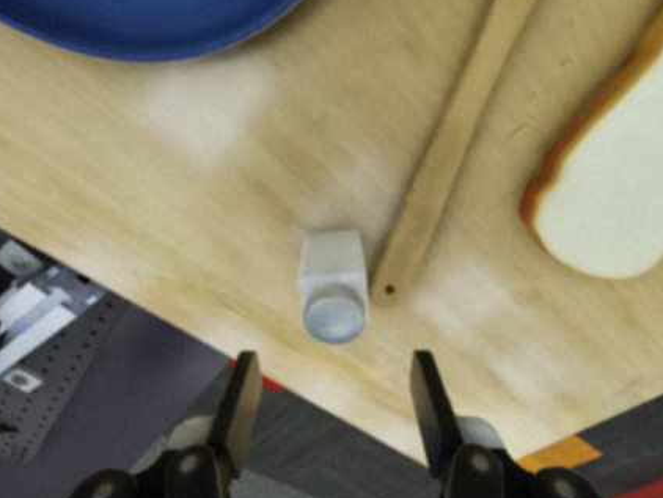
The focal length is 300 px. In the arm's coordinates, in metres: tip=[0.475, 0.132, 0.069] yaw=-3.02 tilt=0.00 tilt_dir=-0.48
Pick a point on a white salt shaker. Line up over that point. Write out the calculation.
White salt shaker: at (321, 259)
Where the gripper would land: (335, 329)
Offset right in the image ≈ -0.008 m
Offset up in the image ≈ 0.021 m
Image right, in the arm's axes = (cos(yaw), sin(yaw)) = (cos(-3.02), sin(-3.02)) = (-0.993, -0.121)
Image up, in the arm's axes = (-sin(yaw), cos(yaw)) = (0.121, -0.993)
Move = offset right · image right + offset up · image up = -0.008 · (-0.993, -0.121) + 0.021 · (0.121, -0.993) = (0.010, -0.020) m
New position = tip + move = (0.475, 0.132) + (0.010, -0.020) = (0.485, 0.112) m
Length of the move = √(0.010² + (-0.020)²) = 0.022 m
Already lined up (within 0.02 m)? 0.022 ≥ 0.02, so no
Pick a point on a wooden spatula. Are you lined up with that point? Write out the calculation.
Wooden spatula: at (487, 47)
Where the gripper would land: (335, 329)
Offset right in the image ≈ 0.071 m
Offset up in the image ≈ 0.116 m
Image right, in the arm's axes = (cos(yaw), sin(yaw)) = (cos(-3.02), sin(-3.02)) = (-0.993, -0.121)
Image up, in the arm's axes = (-sin(yaw), cos(yaw)) = (0.121, -0.993)
Move = offset right · image right + offset up · image up = 0.071 · (-0.993, -0.121) + 0.116 · (0.121, -0.993) = (-0.056, -0.124) m
New position = tip + move = (0.475, 0.132) + (-0.056, -0.124) = (0.419, 0.008) m
Length of the move = √((-0.056)² + (-0.124)²) = 0.136 m
Lined up (within 0.02 m)? 0.136 ≥ 0.02, so no
